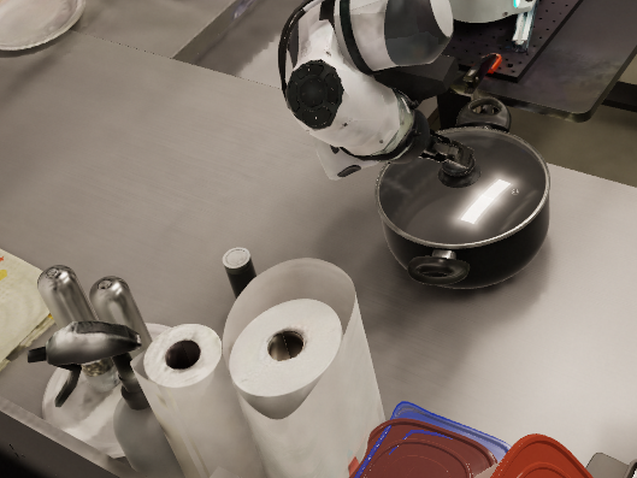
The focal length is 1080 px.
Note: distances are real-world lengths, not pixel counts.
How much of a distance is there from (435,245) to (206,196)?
0.478m

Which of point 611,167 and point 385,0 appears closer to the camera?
point 385,0

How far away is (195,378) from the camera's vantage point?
44.78 inches

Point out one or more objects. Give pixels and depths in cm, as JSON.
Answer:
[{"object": "empty paper plate", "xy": [28, 5], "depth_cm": 231.1}, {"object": "black pot", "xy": [464, 275], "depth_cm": 140.5}]

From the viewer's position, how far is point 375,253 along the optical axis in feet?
5.280

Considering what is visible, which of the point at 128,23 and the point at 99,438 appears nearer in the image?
the point at 99,438

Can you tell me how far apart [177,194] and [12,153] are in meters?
0.365

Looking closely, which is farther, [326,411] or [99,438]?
[99,438]

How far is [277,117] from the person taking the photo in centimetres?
188.6

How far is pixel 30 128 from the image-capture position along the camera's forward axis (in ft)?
6.546

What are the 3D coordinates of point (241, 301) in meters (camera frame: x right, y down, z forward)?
(-0.086, 0.070, 1.203)

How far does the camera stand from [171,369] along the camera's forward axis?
1.153 meters

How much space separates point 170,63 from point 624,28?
83.8 centimetres

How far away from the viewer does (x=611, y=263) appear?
151.2 centimetres

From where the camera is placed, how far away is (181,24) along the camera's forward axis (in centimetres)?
215.4

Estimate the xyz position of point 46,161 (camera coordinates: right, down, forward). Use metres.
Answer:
(-0.480, -0.136, 1.914)

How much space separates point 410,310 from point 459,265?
0.136 meters

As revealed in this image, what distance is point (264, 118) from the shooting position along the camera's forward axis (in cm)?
189.0
